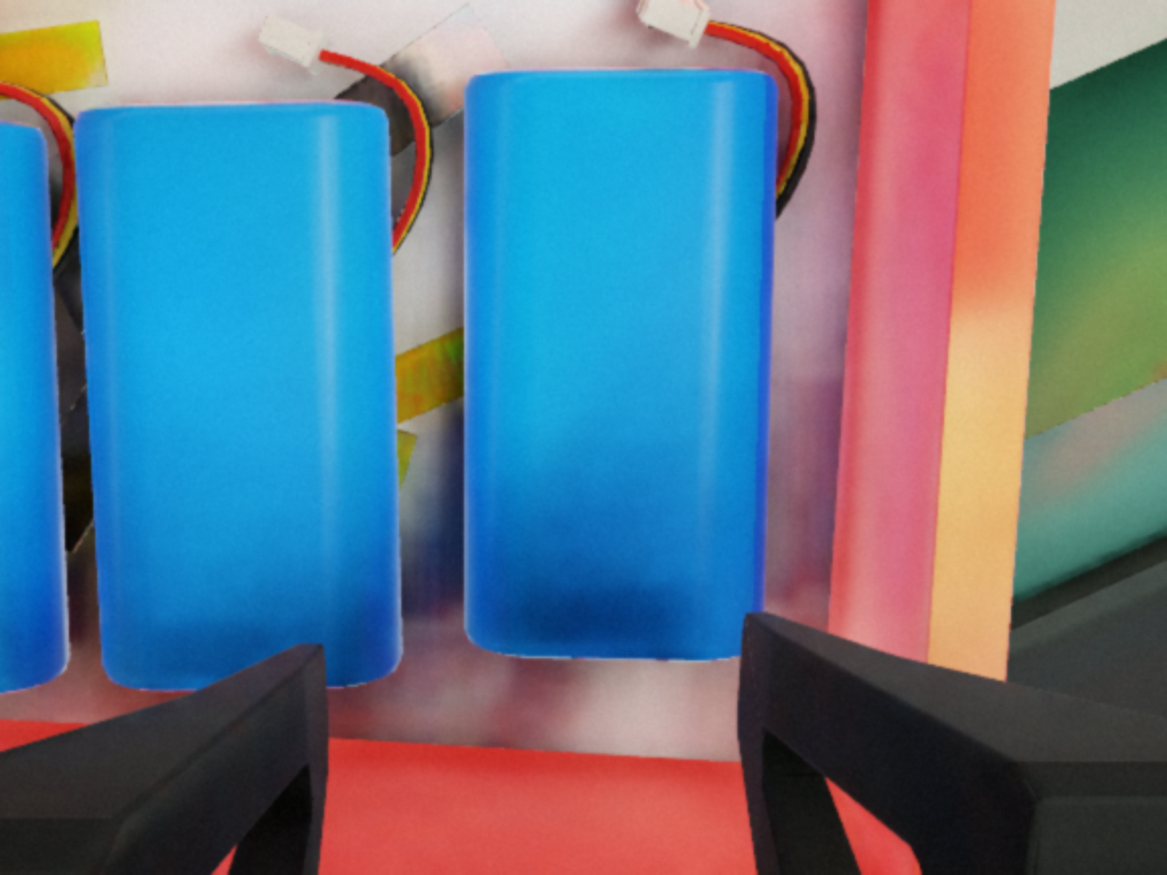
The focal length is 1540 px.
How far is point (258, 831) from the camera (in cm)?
14.7
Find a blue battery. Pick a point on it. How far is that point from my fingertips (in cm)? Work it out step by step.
Where the fingertips would meet: at (533, 684), depth ≈ 16.3 cm
Blue battery: at (205, 485), depth ≈ 17.6 cm
Ahead = object depth − fingertip depth = 17.6 − 16.3 = 1.3 cm
Right of the fingertips ≈ -3.7 cm
Down from the fingertips ≈ -2.1 cm
Straight-line distance = √(ahead² + right² + down²) = √(1.3² + (-3.7)² + (-2.1)²) = 4.4 cm
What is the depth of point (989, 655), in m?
0.153
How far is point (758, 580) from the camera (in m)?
0.180
